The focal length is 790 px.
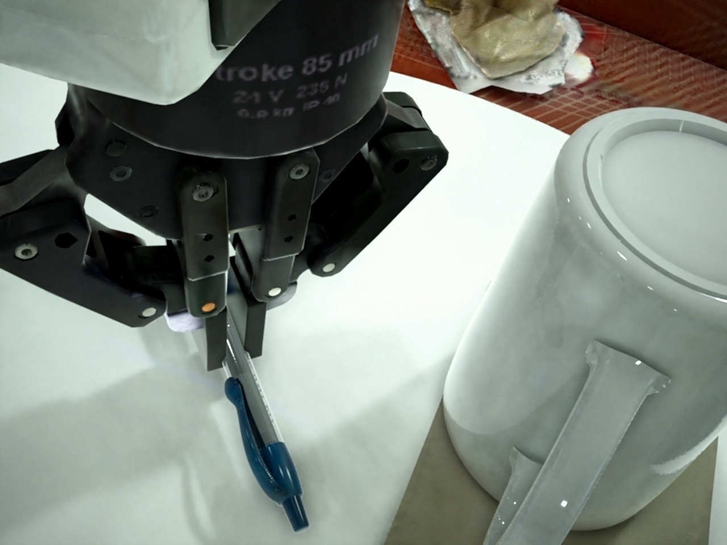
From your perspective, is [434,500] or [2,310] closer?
[434,500]

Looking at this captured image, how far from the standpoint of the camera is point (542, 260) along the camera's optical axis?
21.8cm

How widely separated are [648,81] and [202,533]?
0.867 m

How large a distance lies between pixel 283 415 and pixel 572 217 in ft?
0.452

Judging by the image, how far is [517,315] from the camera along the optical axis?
0.234 metres

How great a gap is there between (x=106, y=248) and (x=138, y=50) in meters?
0.165

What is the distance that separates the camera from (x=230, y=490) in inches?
10.64

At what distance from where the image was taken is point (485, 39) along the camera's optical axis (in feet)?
3.024

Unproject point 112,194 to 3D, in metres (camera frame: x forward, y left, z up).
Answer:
(0.193, 0.061, 0.019)

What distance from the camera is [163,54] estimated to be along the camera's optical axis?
0.084 metres

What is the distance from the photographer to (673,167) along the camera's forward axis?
0.223 metres

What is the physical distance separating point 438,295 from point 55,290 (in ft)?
0.568

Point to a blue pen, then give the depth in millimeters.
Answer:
(263, 447), 258 millimeters

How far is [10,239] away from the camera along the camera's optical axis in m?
0.189

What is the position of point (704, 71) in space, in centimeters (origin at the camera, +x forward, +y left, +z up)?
(99.8, -43.0, 25.3)

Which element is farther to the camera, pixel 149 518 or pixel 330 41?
pixel 149 518

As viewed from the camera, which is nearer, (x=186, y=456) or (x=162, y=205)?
(x=162, y=205)

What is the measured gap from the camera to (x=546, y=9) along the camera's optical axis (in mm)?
967
